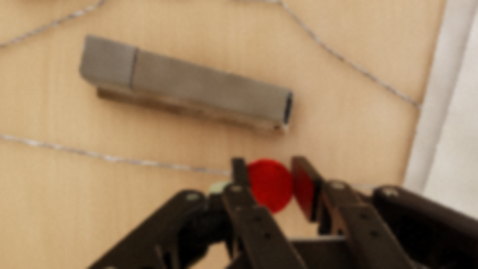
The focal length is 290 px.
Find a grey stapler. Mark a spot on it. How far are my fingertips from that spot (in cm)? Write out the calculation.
Where the fingertips would meet: pixel (268, 172), depth ≈ 16.9 cm
Grey stapler: pixel (194, 88), depth ≈ 16.8 cm
Ahead = object depth - fingertip depth = 16.8 - 16.9 = -0.1 cm
Right of the fingertips ≈ -4.1 cm
Down from the fingertips ≈ -4.8 cm
Straight-line distance = sqrt(ahead^2 + right^2 + down^2) = sqrt((-0.1)^2 + (-4.1)^2 + (-4.8)^2) = 6.3 cm
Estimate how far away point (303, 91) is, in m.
0.207
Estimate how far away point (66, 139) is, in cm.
21.6
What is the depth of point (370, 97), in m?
0.205
